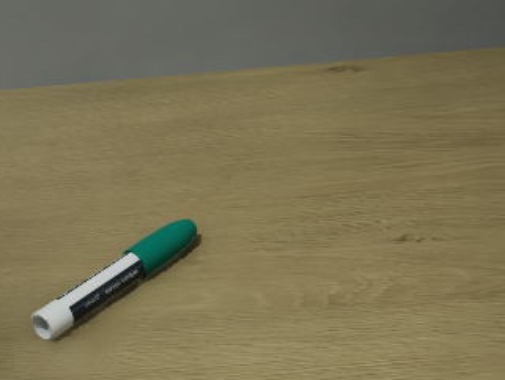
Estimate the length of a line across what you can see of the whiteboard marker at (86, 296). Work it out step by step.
True size: about 7.7 cm
Edge pixels: (34, 332), (139, 261)
Size in the image = sqrt((139 - 34)^2 + (332 - 261)^2) = 127 px
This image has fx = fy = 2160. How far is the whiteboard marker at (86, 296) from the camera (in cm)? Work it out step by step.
Distance from the camera = focal length * true size / size in the image = 2160 * 7.7 / 127 = 131.0 cm
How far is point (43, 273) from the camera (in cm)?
129.8
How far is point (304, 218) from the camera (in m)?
1.287
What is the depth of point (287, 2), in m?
1.850
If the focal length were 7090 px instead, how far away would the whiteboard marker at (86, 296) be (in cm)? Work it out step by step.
Distance from the camera = focal length * true size / size in the image = 7090 * 7.7 / 127 = 429.9 cm
